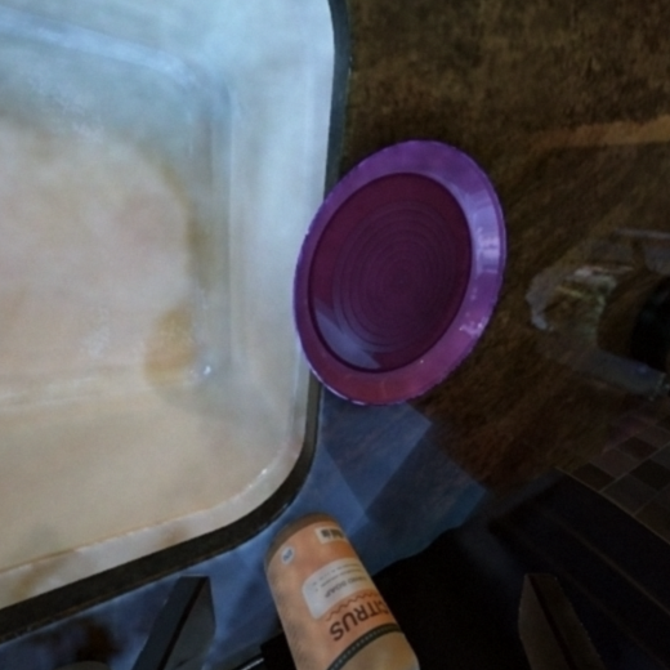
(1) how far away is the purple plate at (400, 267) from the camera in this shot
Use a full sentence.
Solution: The distance between the camera and the purple plate at (400, 267) comes out to 24.6 cm.
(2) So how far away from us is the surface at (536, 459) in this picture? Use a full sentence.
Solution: Measured from the camera, the surface at (536, 459) is 49.6 cm away.
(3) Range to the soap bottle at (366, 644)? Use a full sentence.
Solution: The range from the camera to the soap bottle at (366, 644) is 21.0 cm.
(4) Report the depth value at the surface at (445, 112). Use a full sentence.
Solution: The surface at (445, 112) has a depth from the camera of 22.1 cm.
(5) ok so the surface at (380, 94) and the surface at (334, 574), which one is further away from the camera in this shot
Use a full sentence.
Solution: Of the surface at (380, 94) and the surface at (334, 574), the one with the larger depth is the surface at (334, 574).
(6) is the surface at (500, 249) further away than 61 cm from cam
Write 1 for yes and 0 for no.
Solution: 0
